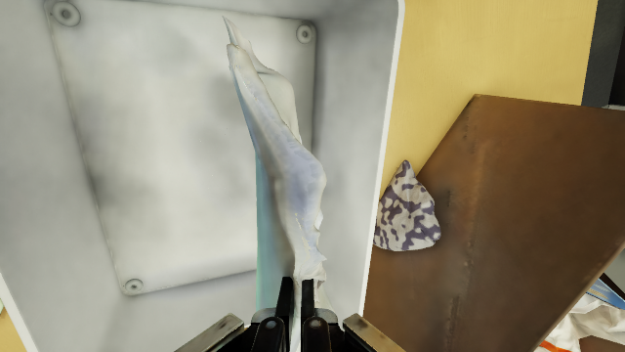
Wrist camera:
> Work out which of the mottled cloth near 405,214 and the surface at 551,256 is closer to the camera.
The surface at 551,256.
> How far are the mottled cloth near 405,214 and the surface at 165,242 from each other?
Roughly 34.7 centimetres.
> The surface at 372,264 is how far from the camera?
Roughly 48.6 centimetres.
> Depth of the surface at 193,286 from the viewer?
Roughly 40.4 centimetres.
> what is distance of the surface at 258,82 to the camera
Roughly 13.7 centimetres.
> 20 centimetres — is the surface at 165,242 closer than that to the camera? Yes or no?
No.
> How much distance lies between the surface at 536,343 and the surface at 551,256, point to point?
Roughly 9.0 centimetres.
